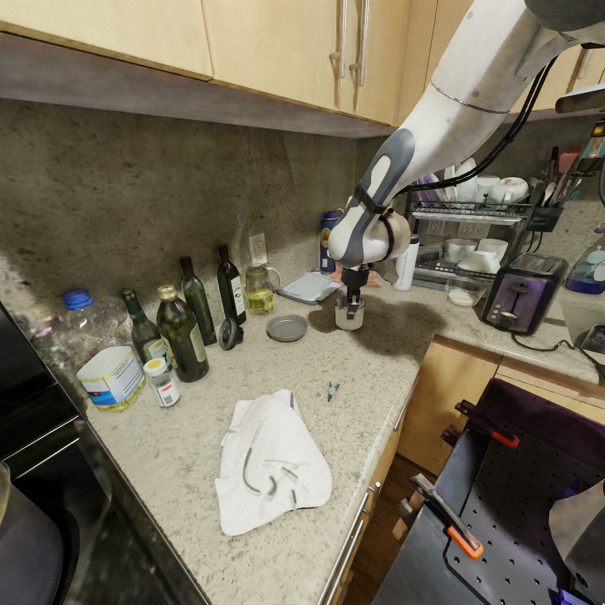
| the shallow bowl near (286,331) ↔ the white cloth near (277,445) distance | 41.3 cm |
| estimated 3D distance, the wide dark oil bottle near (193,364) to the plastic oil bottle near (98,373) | 18.0 cm |
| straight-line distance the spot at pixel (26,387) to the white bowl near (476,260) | 125.9 cm |
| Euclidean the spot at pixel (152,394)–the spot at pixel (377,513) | 109.8 cm |
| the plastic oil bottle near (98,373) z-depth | 50.0 cm |
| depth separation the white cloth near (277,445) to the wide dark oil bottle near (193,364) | 19.0 cm |
